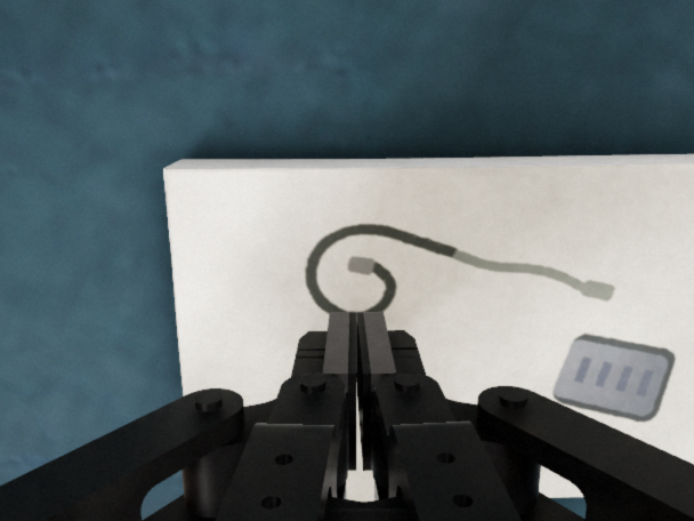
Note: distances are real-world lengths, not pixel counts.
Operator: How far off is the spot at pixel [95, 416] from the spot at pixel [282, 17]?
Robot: About 14.7 cm
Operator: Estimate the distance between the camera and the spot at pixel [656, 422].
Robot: About 19.5 cm
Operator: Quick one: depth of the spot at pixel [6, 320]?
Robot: About 20.8 cm
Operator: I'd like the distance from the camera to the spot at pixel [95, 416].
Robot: About 21.8 cm
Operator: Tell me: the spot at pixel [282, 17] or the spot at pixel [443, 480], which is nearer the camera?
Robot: The spot at pixel [443, 480]
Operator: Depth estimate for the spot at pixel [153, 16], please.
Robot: About 18.3 cm
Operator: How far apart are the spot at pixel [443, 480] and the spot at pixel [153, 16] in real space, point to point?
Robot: About 15.9 cm
